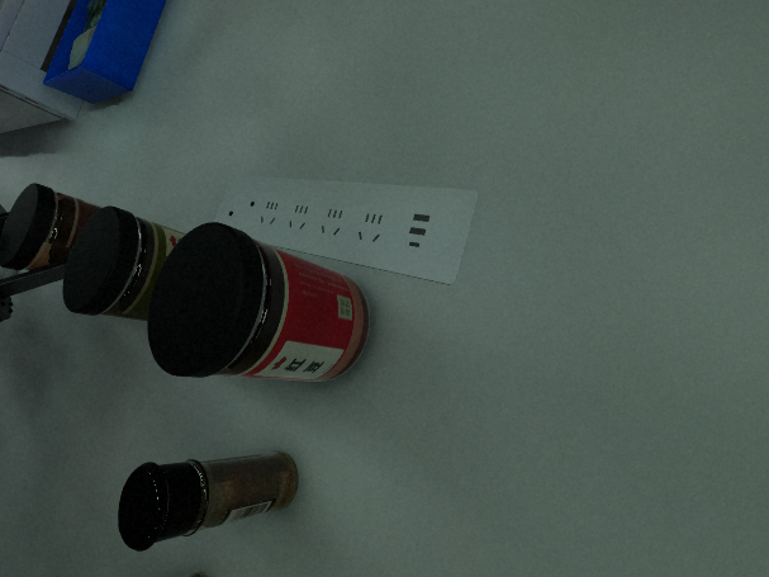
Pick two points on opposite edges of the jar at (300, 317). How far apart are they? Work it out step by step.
True size ~ 7.6 cm
Edges: (284, 378), (316, 262)
Apparent size = sqrt((316 - 284)**2 + (378 - 262)**2) = 120 px
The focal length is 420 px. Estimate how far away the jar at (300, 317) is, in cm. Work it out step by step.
Depth = focal length * true size / apparent size = 420 * 7.6 / 120 = 26.6 cm
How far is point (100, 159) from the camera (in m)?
0.717
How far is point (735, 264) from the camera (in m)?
0.196
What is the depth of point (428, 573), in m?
0.234
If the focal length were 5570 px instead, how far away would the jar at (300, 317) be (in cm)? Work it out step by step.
Depth = focal length * true size / apparent size = 5570 * 7.6 / 120 = 352.8 cm
